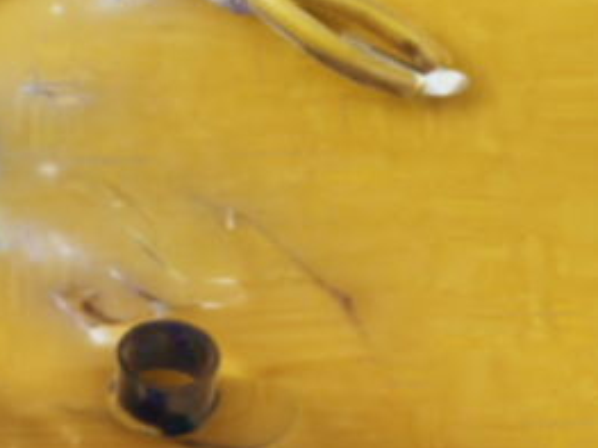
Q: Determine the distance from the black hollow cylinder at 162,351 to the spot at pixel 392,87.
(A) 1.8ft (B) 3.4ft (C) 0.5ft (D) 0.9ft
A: C
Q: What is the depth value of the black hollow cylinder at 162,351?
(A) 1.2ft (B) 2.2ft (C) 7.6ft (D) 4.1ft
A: D
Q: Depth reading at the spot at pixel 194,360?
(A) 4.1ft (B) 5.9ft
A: A
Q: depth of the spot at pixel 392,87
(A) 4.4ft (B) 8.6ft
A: A
